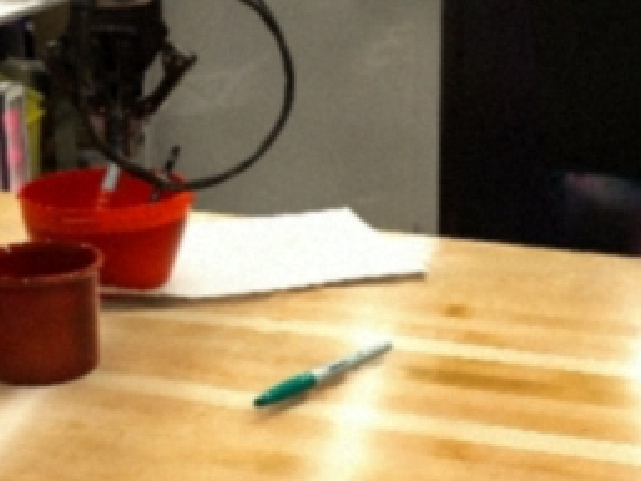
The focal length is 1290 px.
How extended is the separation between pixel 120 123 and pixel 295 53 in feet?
4.430

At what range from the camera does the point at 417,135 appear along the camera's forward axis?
7.140 feet

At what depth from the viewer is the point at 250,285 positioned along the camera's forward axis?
1.082 metres

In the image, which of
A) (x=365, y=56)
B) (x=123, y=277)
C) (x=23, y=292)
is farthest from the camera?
(x=365, y=56)

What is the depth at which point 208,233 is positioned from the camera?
1.228 meters

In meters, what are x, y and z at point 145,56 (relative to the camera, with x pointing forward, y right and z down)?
(1.064, -0.142, -0.150)

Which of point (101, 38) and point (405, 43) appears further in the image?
point (405, 43)

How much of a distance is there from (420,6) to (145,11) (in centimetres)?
112.9

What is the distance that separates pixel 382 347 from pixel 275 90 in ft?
5.200

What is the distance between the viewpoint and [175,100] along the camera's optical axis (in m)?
2.781

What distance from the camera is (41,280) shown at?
0.870 meters

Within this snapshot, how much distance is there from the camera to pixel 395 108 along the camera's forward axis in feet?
7.249

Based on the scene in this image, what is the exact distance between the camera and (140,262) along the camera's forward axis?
1.045 metres

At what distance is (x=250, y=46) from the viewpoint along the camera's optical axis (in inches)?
99.19

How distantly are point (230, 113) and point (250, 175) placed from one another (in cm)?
13.4

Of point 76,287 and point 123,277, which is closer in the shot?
point 76,287

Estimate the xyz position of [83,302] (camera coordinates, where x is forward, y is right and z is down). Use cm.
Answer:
(89.9, -16.2, 4.3)
